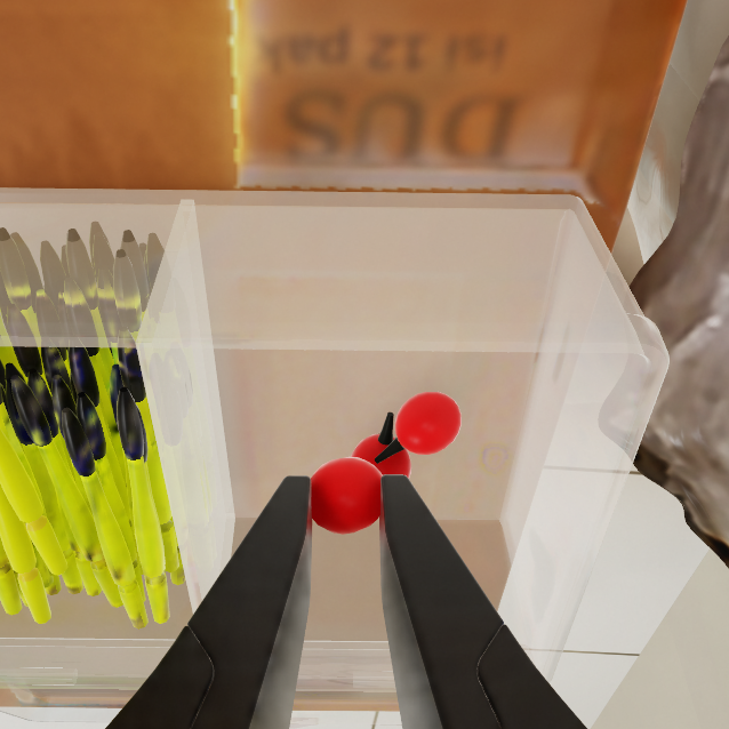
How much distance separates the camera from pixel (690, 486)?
approx. 21.3cm

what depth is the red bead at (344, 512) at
approx. 12.7cm

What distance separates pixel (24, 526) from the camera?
approx. 14.4cm

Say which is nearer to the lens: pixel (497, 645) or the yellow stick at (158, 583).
pixel (497, 645)

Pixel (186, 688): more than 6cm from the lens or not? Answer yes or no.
yes

